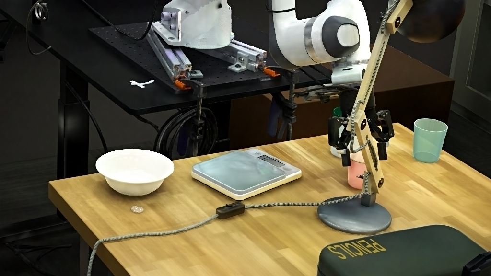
<question>0.05 m of clearance, enough for the teal cup at (427, 134)? Return a boolean.</question>
<answer>False</answer>
<question>Sanity check: how long is the teal cup at (427, 134) really? Give it in meters. Roughly is fine. Digits only.</question>
<answer>0.1</answer>
<question>Quick check: the white bowl at (141, 165) wider than 0.067 m? Return a boolean.</question>
<answer>True</answer>
<question>How far are the white bowl at (141, 165) and the scale at (232, 169) from each other? Give it in meters. Roughly is fine. Digits only.</question>
<answer>0.2</answer>
